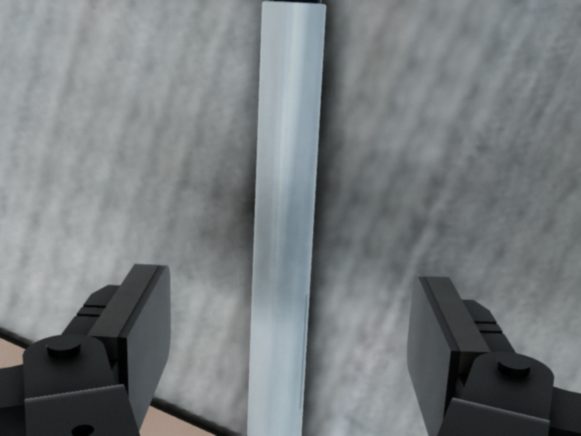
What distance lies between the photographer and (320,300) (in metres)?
0.18

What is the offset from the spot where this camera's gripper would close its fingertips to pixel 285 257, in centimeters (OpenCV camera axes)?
(-0.1, -1.3, 1.0)

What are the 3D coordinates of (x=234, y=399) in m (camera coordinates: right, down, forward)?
(-0.015, 0.048, 0.192)

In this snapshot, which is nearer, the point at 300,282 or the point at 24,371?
the point at 24,371

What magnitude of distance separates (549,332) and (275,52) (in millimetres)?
101

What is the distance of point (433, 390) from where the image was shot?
130 mm

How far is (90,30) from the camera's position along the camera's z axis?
16.5 cm

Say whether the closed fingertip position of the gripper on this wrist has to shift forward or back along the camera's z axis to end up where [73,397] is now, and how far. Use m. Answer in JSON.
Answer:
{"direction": "back", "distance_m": 0.064}

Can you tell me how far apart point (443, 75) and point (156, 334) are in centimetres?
8.7

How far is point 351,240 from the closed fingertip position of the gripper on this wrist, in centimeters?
3.4

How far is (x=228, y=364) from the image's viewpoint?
18.9 centimetres

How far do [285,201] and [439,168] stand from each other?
0.04 m

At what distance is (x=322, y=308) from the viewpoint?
184mm

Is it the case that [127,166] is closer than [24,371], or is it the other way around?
[24,371]

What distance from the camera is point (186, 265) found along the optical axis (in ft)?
0.59

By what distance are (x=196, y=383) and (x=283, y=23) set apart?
3.79 inches

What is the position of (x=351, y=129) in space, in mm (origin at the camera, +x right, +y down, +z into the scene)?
(14, -21, 170)

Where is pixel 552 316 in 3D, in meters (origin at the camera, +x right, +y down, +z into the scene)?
(0.067, 0.025, 0.184)

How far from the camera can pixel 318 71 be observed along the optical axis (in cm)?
15.5

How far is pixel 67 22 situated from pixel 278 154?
2.26 inches

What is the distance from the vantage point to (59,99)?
170 mm

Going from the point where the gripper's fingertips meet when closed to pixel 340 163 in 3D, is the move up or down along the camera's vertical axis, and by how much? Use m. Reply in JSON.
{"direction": "up", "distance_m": 0.034}

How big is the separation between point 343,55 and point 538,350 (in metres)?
0.09

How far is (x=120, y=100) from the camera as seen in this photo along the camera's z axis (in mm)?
169
